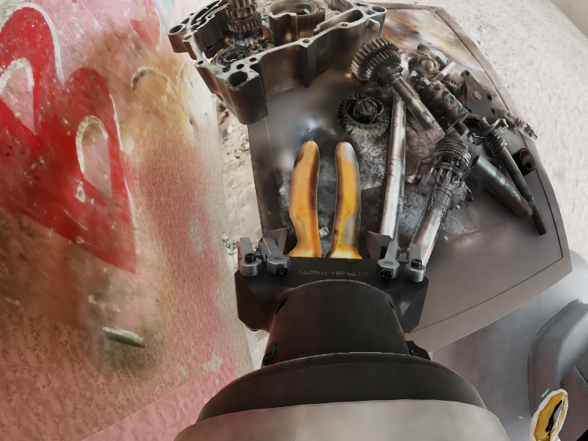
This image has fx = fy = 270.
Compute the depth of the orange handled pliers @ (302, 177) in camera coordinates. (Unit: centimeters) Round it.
23

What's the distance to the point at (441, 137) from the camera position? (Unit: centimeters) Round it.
23

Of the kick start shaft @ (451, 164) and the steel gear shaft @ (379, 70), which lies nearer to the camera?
kick start shaft

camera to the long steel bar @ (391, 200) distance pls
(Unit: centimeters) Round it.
22

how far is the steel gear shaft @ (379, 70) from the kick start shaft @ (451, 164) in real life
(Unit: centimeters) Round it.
12

